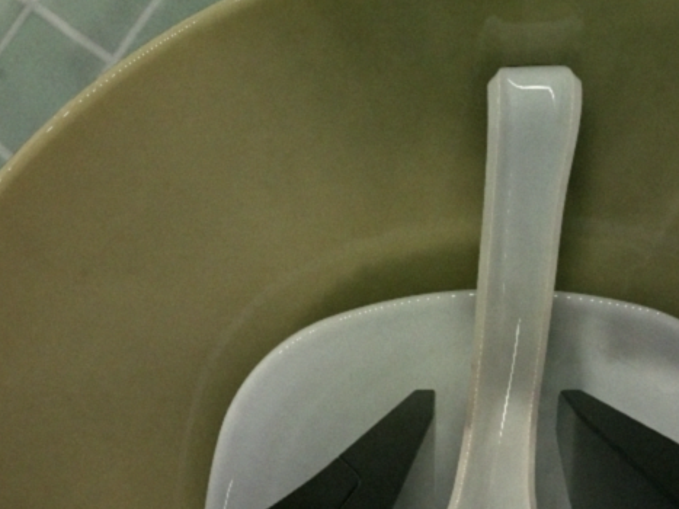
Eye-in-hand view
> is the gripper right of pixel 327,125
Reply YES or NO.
YES
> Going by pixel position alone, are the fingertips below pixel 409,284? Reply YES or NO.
YES
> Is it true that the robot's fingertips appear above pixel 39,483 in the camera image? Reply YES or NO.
YES
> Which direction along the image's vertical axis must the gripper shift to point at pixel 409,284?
up
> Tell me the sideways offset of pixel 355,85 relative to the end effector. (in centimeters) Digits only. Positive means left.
+2.8
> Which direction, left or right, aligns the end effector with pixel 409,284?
left
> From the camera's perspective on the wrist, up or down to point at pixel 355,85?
up
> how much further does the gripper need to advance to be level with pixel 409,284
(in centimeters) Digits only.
3.3
